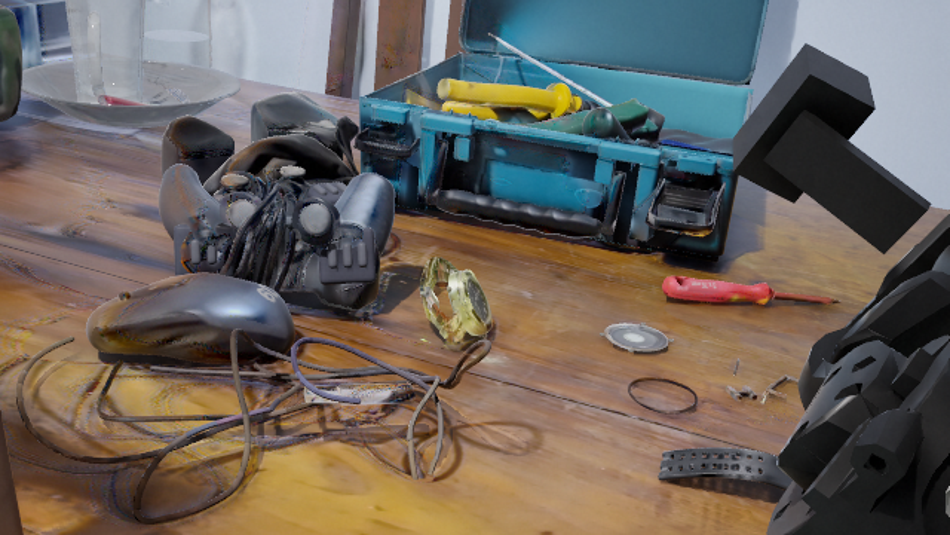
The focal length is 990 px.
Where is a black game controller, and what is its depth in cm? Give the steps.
Position in the image: (285, 250)
Edges: (167, 232), (387, 242)
Size in the image = √((387 - 167)² + (242 - 232)²) = 220 px
Actual size ≈ 13.7 cm
Distance = focal length × actual size / size in the image = 990 × 13.7 / 220 = 61.6 cm
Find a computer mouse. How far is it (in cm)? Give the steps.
Position in the image: (164, 323)
Edges: (99, 306), (295, 327)
Size in the image = √((295 - 99)² + (327 - 306)²) = 197 px
Actual size ≈ 11.1 cm
Distance = focal length × actual size / size in the image = 990 × 11.1 / 197 = 55.8 cm
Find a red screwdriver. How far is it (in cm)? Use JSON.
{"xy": [722, 287], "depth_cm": 71.7}
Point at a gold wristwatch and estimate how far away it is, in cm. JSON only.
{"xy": [468, 315], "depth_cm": 61.5}
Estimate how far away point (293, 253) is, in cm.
62.3
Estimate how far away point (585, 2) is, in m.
1.062
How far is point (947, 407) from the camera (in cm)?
19.8
